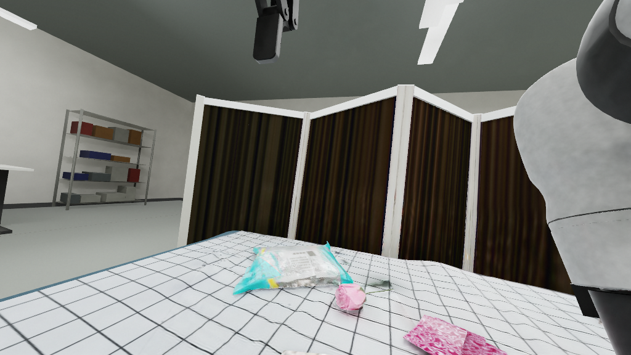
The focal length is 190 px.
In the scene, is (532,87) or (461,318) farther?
(461,318)

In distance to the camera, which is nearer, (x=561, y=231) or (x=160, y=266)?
(x=561, y=231)

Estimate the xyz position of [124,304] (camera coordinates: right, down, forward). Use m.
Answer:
(-0.281, 0.186, 0.282)

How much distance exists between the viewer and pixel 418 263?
0.57 metres

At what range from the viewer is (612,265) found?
0.12m

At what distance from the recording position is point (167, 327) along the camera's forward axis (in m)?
0.25

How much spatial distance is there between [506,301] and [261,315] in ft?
1.65

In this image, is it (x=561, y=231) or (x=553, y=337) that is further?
(x=553, y=337)

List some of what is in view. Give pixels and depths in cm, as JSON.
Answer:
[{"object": "table", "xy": [24, 293], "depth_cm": 28.6}, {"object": "pink rose flower", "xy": [354, 295], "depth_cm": 31.7}, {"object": "pink patterned rectangle", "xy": [431, 341], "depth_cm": 26.5}]

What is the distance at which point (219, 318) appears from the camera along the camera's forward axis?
0.27 meters

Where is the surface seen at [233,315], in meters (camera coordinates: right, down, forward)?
(-0.120, 0.203, 0.283)

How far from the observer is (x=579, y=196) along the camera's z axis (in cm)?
14.0

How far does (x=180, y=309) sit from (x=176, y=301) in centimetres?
2.4

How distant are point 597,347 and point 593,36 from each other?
48.8 cm

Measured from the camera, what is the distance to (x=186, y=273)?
15.16 inches

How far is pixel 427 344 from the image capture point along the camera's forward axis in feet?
0.84

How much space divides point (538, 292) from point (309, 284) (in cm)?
56.3

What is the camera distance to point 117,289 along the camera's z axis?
312 millimetres
